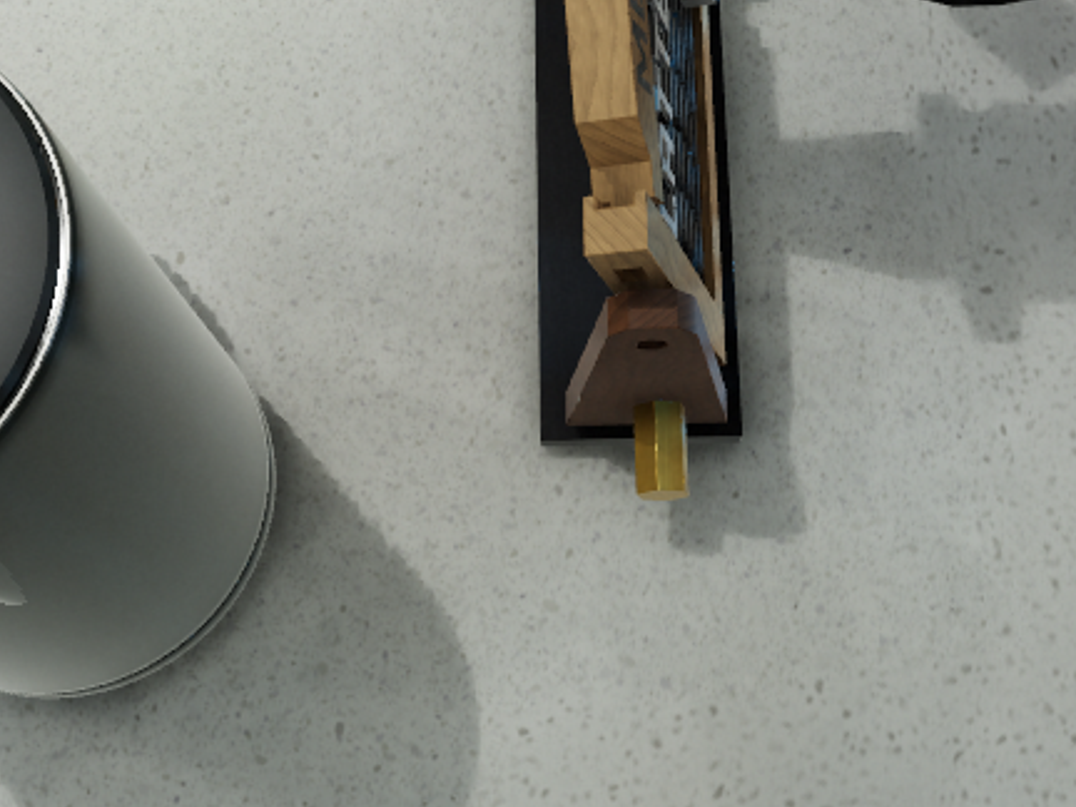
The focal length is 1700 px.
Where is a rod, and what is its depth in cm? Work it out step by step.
Position in the image: (663, 454)
Edges: (659, 401), (662, 500)
Apparent size = √((662 − 659)² + (500 − 401)²) = 99 px
Physical size ≈ 3.2 cm
Distance from the camera = focal length × physical size / apparent size = 1700 × 3.2 / 99 = 54.9 cm
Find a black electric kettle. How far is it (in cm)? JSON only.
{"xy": [1, 414], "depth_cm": 35.7}
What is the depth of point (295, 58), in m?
0.644
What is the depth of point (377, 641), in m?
0.573
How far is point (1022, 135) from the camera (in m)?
0.639
